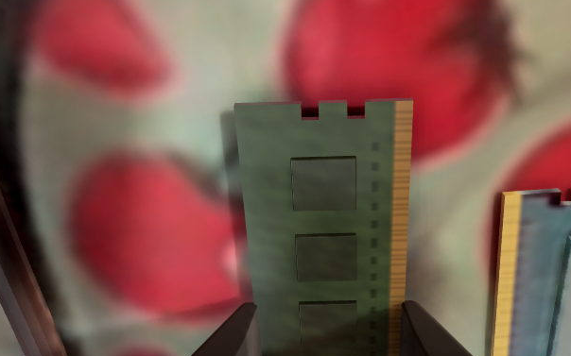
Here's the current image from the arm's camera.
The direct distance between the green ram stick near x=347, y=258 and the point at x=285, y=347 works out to 0.024m.
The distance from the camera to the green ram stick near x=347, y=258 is 0.101m.
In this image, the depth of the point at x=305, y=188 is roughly 0.095m.
